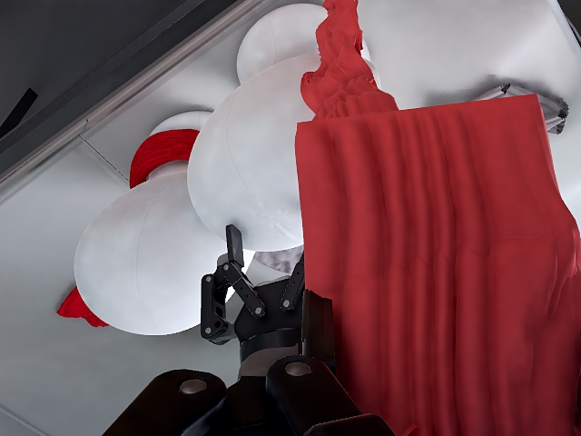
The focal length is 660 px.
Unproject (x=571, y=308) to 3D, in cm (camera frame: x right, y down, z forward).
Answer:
(5.9, 1.9, 13.8)

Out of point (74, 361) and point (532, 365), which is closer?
point (532, 365)

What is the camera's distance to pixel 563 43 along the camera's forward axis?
778mm

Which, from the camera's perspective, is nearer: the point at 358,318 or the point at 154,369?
the point at 358,318

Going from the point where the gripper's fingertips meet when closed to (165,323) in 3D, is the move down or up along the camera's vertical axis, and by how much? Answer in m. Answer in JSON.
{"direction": "down", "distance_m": 0.087}

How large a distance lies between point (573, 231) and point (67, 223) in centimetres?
93.3

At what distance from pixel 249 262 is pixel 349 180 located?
600 mm

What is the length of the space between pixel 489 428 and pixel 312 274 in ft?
0.179

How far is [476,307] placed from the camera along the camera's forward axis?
13.4cm

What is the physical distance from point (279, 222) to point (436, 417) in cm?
48.1

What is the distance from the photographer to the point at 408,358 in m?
0.135

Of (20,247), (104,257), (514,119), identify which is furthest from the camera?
(20,247)

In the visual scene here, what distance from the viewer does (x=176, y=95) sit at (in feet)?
2.791

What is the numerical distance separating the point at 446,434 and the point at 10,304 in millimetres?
1099

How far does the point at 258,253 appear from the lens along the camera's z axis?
3.307 ft

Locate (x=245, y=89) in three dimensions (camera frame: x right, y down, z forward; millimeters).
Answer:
(-43, -124, 639)

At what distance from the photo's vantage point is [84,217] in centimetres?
98.4

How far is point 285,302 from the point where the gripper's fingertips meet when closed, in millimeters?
381

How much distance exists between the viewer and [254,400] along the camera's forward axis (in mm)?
120

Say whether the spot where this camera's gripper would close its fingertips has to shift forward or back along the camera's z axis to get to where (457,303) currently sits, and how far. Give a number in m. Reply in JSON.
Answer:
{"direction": "back", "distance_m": 0.029}

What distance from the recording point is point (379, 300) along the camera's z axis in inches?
5.67

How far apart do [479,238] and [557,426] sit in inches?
1.64

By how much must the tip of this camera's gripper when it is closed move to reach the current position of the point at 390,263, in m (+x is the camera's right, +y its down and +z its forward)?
(-0.014, -0.016, -0.019)

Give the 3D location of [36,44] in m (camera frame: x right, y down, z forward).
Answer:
(-0.598, -0.410, 1.565)

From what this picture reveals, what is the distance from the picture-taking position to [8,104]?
167.2cm

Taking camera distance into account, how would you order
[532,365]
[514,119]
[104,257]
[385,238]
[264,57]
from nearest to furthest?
[532,365] → [385,238] → [514,119] → [104,257] → [264,57]
